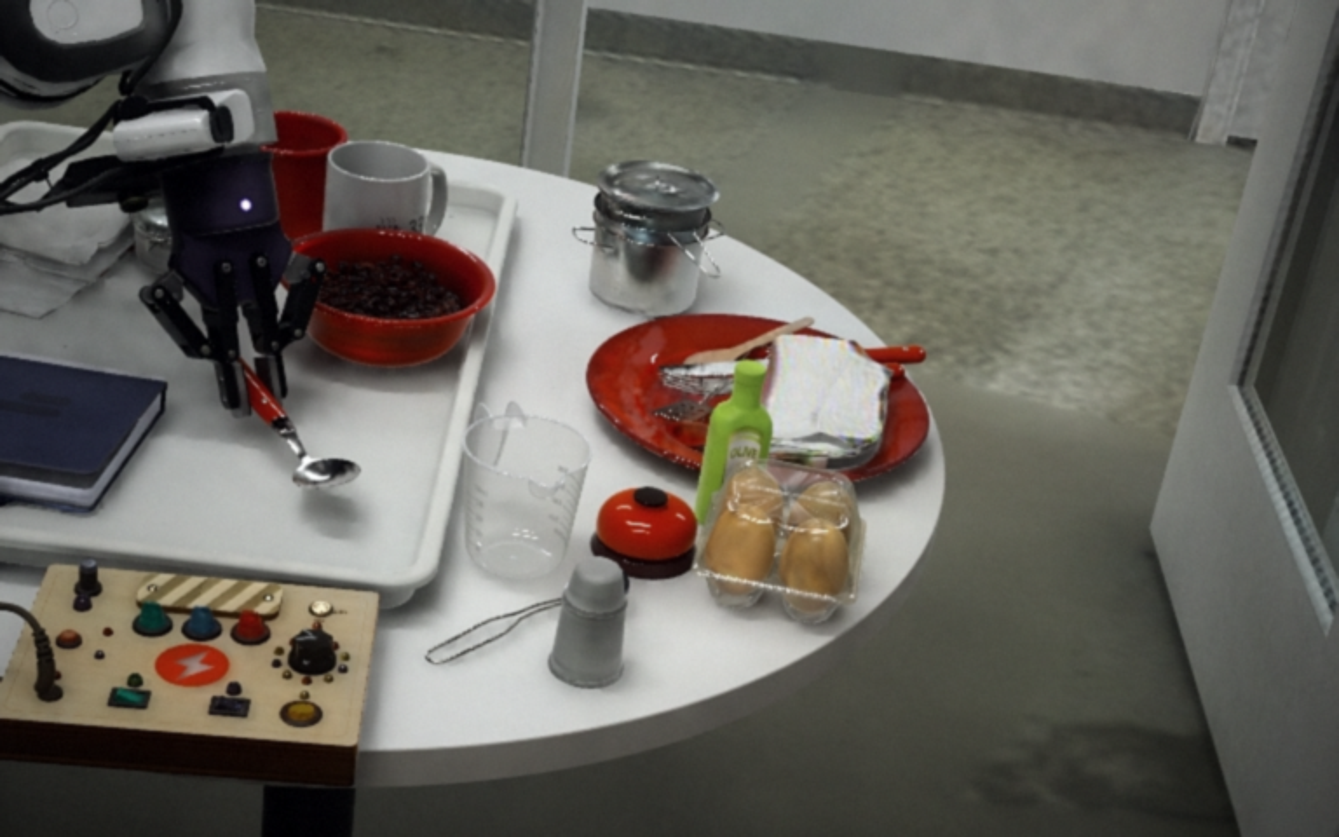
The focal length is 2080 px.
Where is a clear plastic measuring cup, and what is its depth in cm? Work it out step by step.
Position in the image: (522, 459)
Edge pixels: (493, 573), (535, 415)
Size in the image = √((535 − 493)² + (573 − 415)²) = 163 px
Real size ≈ 10.7 cm
Depth = focal length × real size / size in the image = 2080 × 10.7 / 163 = 136.5 cm
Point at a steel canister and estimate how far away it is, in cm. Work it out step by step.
Position in the image: (621, 269)
Edge pixels: (591, 253), (693, 298)
Size in the image = √((693 − 591)² + (298 − 253)²) = 111 px
Real size ≈ 9.2 cm
Depth = focal length × real size / size in the image = 2080 × 9.2 / 111 = 172.4 cm
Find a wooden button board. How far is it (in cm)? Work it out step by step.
Position in the image: (234, 710)
Edge pixels: (12, 657), (368, 687)
Size in the image = √((368 − 12)² + (687 − 657)²) = 357 px
Real size ≈ 19.4 cm
Depth = focal length × real size / size in the image = 2080 × 19.4 / 357 = 113.0 cm
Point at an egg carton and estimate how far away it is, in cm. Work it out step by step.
Position in the image: (811, 546)
Edge pixels: (702, 523), (864, 555)
Size in the image = √((864 − 702)² + (555 − 523)²) = 165 px
Real size ≈ 10.6 cm
Depth = focal length × real size / size in the image = 2080 × 10.6 / 165 = 133.6 cm
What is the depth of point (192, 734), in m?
1.104
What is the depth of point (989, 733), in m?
2.506
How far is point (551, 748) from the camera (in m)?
1.194
